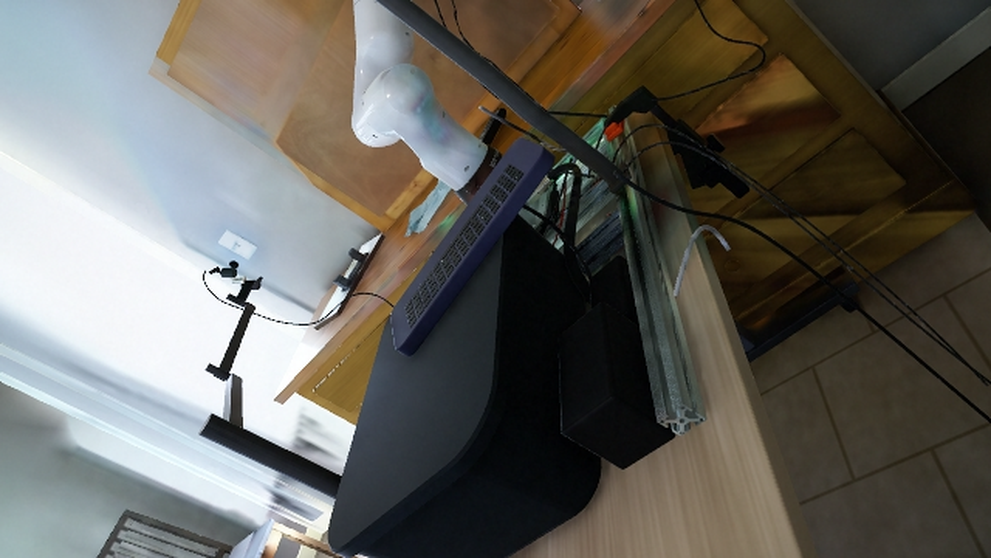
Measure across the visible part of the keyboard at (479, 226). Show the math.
Physical size ≈ 36.7 cm
Opposite edges: (394, 344), (540, 144)
Size in the image = √((540 − 394)² + (344 − 144)²) = 248 px
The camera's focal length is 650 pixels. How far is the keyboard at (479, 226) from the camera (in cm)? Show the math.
Depth = focal length × physical size / size in the image = 650 × 36.7 / 248 = 96.2 cm
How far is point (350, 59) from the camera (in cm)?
172.8
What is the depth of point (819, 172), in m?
1.380
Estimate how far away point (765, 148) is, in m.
1.358
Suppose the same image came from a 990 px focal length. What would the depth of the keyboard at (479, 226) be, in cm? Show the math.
Depth = focal length × physical size / size in the image = 990 × 36.7 / 248 = 146.5 cm
